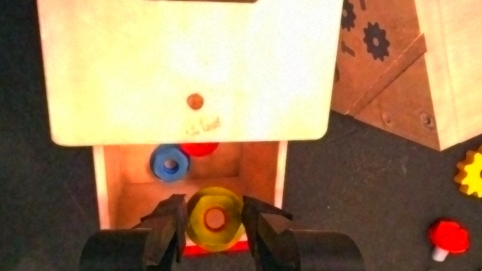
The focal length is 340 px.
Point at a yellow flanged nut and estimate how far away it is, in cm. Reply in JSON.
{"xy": [200, 210], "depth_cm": 17.6}
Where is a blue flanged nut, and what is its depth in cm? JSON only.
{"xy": [158, 161], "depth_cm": 27.4}
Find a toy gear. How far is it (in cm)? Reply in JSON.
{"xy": [470, 164], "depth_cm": 33.9}
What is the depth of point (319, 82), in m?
0.185
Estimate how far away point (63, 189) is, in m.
0.292
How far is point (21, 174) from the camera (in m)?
0.283
